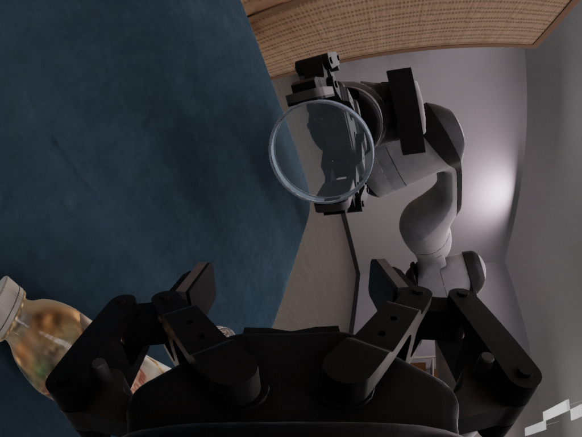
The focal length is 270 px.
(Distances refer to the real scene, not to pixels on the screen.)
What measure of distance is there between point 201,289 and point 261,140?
1.266 ft

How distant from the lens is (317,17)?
640 mm

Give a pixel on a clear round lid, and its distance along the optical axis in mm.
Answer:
(327, 156), 148 mm

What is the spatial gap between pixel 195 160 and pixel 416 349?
0.295 metres

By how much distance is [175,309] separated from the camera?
9.0 cm

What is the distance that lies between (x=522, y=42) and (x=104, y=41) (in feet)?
4.297

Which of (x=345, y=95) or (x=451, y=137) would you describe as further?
(x=451, y=137)

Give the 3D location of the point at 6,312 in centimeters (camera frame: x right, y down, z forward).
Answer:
(-14.4, 4.7, 7.9)

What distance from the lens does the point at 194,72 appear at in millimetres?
307

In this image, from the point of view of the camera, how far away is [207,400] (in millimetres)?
52

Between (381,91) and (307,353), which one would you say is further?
(381,91)

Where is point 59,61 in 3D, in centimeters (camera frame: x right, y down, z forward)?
(-18.9, -12.8, 14.2)

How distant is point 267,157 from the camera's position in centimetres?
48.7

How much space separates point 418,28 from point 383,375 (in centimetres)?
101.0

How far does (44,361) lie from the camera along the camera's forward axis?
0.287ft

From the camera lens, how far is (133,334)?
9.1cm

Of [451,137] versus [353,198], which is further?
[451,137]

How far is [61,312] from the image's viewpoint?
0.110 metres
